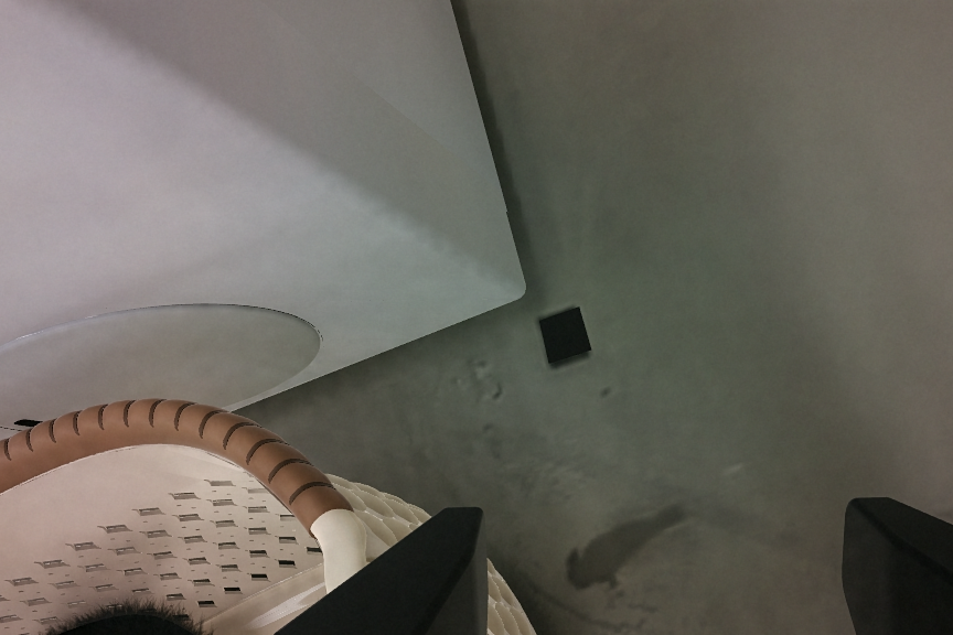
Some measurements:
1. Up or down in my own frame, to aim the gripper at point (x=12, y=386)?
down
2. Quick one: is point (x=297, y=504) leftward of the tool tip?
yes
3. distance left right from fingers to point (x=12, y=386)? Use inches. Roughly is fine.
7 inches left
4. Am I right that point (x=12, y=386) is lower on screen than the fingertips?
no
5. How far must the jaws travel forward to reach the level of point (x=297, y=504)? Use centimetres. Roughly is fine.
roughly 11 centimetres
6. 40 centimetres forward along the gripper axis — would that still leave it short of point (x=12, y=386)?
no
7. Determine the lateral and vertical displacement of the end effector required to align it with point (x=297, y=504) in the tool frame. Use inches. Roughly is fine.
3 inches left, 2 inches down
